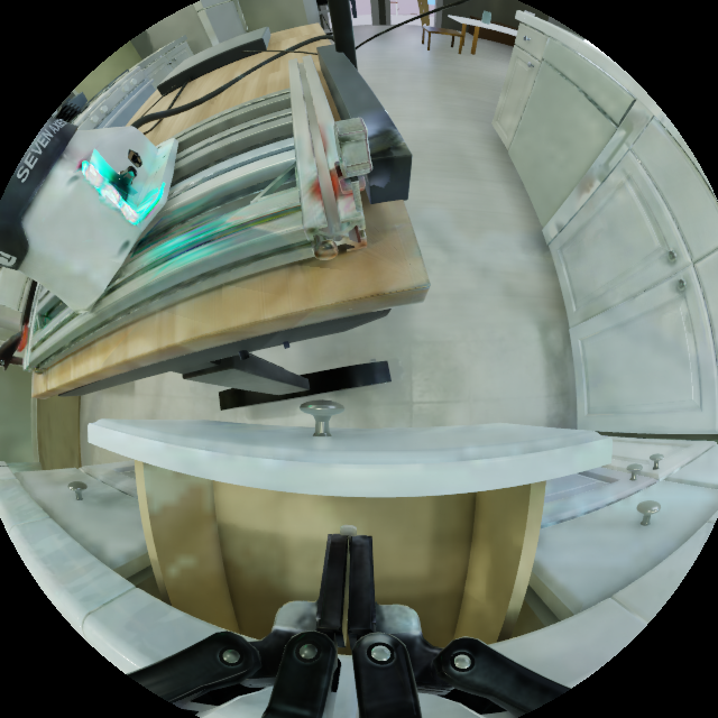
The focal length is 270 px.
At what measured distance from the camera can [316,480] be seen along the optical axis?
4.19 inches

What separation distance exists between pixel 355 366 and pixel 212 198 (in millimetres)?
664

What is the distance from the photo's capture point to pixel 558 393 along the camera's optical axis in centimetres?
90.0

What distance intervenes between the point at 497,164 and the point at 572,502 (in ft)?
5.466

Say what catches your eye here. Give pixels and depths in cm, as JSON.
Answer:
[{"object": "cabinet door", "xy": [635, 387], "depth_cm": 48.4}]

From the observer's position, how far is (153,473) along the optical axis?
0.149m

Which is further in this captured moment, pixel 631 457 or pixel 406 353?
pixel 406 353

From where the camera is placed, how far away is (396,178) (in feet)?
0.545

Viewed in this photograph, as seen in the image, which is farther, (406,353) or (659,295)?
(406,353)

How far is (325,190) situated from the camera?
16.7 cm

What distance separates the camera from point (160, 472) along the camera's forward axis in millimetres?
157

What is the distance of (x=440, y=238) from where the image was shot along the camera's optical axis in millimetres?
1060

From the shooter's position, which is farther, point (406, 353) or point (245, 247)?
point (406, 353)

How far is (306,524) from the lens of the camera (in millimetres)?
213

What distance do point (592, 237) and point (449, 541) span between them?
1009 mm

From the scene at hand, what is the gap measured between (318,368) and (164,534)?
864 mm

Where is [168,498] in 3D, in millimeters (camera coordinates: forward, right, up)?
(159, -153, -112)

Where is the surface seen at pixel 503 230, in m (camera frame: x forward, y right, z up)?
(1.047, 0.677, 0.604)
